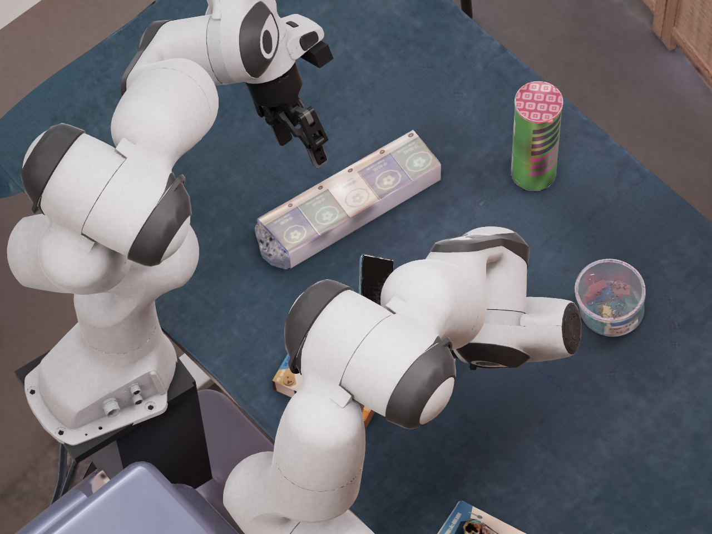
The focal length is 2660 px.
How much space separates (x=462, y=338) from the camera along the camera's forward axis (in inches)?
127.86

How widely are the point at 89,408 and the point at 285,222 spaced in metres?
0.415

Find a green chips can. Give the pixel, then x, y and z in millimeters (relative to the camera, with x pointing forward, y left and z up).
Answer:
[538,160], at (3931, -270, 158)

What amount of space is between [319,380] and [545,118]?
0.840m

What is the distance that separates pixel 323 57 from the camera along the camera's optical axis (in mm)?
3688

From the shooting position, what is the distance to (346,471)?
3.168 metres

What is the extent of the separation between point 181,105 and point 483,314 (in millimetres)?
452

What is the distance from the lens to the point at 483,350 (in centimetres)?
347.3

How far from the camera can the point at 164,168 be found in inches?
128.01

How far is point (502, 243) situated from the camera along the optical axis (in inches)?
136.14

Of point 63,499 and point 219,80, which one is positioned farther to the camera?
point 63,499

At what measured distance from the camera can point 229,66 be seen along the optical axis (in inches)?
138.98

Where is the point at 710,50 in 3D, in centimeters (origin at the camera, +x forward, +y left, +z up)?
(481.6, -64.3, 39.2)

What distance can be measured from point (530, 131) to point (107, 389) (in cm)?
71.8

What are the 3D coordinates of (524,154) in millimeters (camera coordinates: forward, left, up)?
(3926, -249, 166)

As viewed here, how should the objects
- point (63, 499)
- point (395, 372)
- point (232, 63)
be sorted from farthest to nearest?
point (63, 499) > point (232, 63) > point (395, 372)

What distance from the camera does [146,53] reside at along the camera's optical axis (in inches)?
138.43

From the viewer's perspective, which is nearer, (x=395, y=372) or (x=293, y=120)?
(x=395, y=372)
